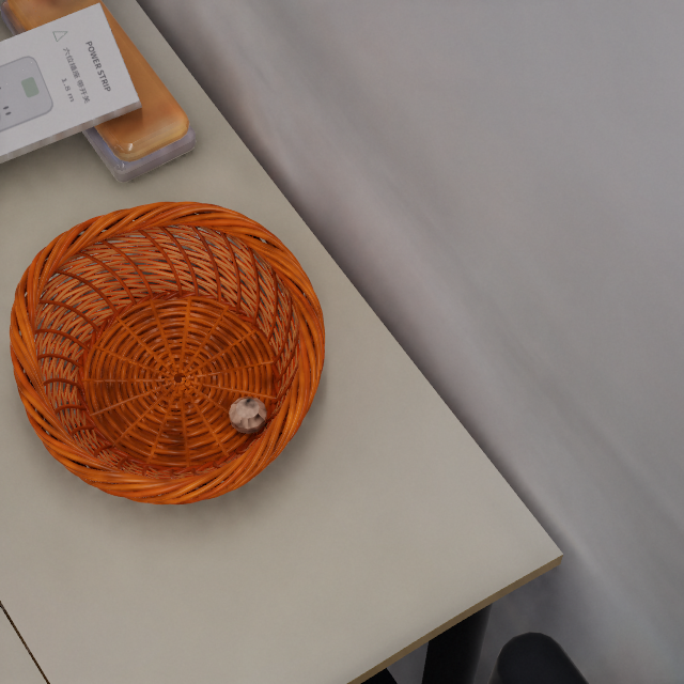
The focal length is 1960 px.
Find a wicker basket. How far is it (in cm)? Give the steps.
Pixel: (196, 345)
Edges: (17, 385), (323, 321)
Size in the image = sqrt((323 - 17)**2 + (385 - 321)**2) = 313 px
Physical size ~ 26.0 cm
Depth = focal length * physical size / size in the image = 1960 * 26.0 / 313 = 162.8 cm
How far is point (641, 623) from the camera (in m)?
1.601
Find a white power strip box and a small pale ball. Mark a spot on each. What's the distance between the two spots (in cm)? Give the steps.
White power strip box: pixel (51, 91), depth ~ 174.0 cm
Small pale ball: pixel (248, 421), depth ~ 166.0 cm
Difference in the image plane ~ 34.1 cm
Depth difference = 174.0 - 166.0 = 8.0 cm
Distance = sqrt(difference in the image plane**2 + depth difference**2) = sqrt(34.1**2 + 8.0**2) = 35.0 cm
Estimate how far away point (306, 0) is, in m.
1.600
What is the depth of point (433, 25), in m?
1.409
